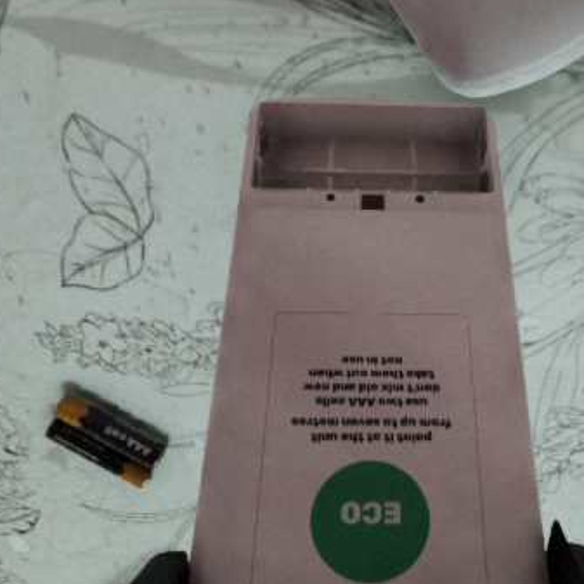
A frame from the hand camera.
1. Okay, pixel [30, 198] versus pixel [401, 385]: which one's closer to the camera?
pixel [401, 385]
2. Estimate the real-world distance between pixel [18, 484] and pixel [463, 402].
27.0 centimetres
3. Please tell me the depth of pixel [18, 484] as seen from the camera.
32.1 centimetres
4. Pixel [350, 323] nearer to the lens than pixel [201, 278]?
yes
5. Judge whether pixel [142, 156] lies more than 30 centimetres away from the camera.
no
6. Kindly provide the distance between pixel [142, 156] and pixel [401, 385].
13.8 centimetres
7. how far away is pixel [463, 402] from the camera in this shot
10.3 centimetres
